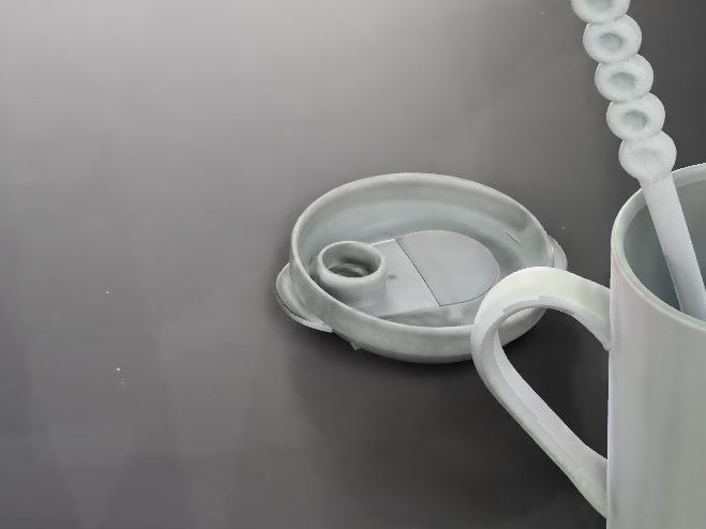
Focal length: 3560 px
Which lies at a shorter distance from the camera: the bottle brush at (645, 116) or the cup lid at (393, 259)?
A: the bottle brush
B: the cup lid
A: the bottle brush
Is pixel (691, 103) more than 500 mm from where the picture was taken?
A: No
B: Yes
B: Yes
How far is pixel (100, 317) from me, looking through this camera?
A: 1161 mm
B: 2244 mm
A: 1161 mm
